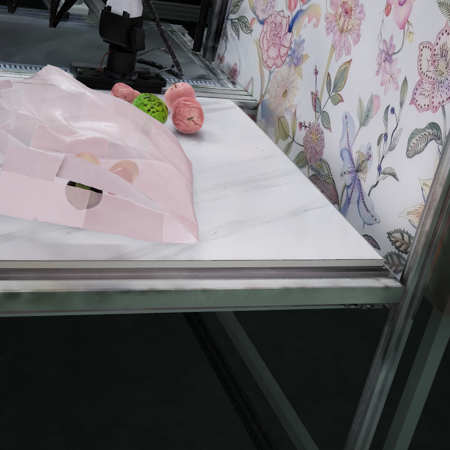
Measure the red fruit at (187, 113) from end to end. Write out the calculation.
Physical size ~ 7.1 cm
Opposite edges: (187, 97), (187, 133)
Apparent size = 133 - 97 = 36 px
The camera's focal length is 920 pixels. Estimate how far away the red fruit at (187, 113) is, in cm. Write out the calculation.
Depth = focal length * physical size / apparent size = 920 * 7.1 / 36 = 181.4 cm
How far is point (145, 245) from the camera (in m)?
1.366
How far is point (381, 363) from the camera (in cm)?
152.6
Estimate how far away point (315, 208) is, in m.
1.615
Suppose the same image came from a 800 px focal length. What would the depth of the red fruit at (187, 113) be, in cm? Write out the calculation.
Depth = focal length * physical size / apparent size = 800 * 7.1 / 36 = 157.8 cm
